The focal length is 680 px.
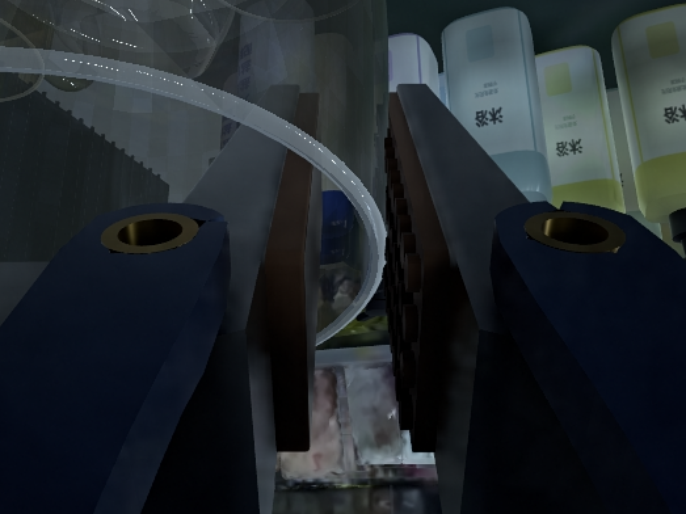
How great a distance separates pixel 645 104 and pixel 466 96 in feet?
0.397

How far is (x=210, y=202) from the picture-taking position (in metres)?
0.059

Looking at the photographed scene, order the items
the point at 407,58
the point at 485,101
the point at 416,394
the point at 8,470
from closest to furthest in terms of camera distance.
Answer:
1. the point at 8,470
2. the point at 416,394
3. the point at 485,101
4. the point at 407,58

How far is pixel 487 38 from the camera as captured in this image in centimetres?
46.4

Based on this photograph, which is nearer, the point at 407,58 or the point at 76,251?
the point at 76,251

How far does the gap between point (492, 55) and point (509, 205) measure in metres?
0.431

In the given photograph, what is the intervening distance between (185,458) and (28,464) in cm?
2.1

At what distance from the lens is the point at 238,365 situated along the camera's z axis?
0.137 ft

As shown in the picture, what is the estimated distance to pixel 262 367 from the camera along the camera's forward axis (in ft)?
0.164

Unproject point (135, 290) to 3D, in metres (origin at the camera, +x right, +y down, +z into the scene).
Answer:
(-0.011, 0.002, 0.036)

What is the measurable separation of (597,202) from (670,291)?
46.7 centimetres

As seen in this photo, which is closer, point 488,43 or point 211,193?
point 211,193

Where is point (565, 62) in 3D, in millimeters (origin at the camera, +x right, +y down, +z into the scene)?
(167, -146, 511)

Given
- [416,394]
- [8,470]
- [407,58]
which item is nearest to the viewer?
[8,470]

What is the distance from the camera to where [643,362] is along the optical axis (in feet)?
0.099

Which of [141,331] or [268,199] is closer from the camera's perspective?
[141,331]

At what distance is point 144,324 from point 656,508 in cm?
2.3

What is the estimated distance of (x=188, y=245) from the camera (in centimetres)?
4.1

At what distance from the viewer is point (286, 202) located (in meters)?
0.061

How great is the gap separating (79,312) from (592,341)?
0.025 m

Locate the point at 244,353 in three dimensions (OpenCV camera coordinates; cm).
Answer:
(-0.6, 0.6, 4.2)

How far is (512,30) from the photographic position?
0.461 metres

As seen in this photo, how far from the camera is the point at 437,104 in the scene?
0.088 metres
